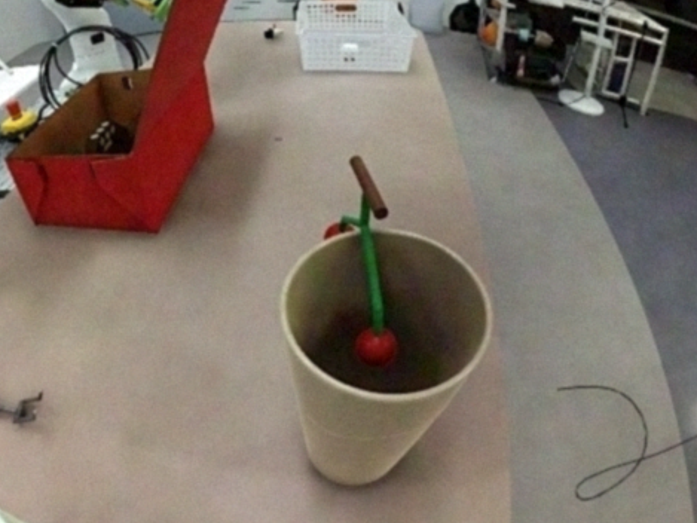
Prompt: checking depth order, the open box at (124, 199) or the red cherries at (379, 342) nearer the camera?
[a] the open box
[b] the red cherries
Response: [b] the red cherries

Prompt: Quick one: depth of the white plastic basket at (369, 49)?
[a] 70.0 cm
[b] 41.6 cm
Response: [a] 70.0 cm

Prompt: distance from the open box at (124, 199) to the red cherries at (379, 342)?
[a] 19.1 cm
[b] 30.9 cm
Response: [b] 30.9 cm

Prompt: Camera-to-spot at pixel (352, 308) range?
[a] 15.1 cm
[b] 23.7 cm
[c] 58.9 cm
[d] 37.4 cm
Response: [b] 23.7 cm

Prompt: How far is the spot at pixel (558, 339) from me, looking through this camera?
[a] 28.5 cm
[b] 49.2 cm
[c] 147.1 cm
[d] 85.1 cm
Response: [c] 147.1 cm

Prompt: Less than 31 cm between the lens and the spot at pixel (232, 217)?
[a] Yes
[b] No
Response: [b] No

Prompt: which one closer to camera, the spot at pixel (485, 300) or the spot at pixel (568, 324)?
[a] the spot at pixel (485, 300)
[b] the spot at pixel (568, 324)
Response: [a] the spot at pixel (485, 300)

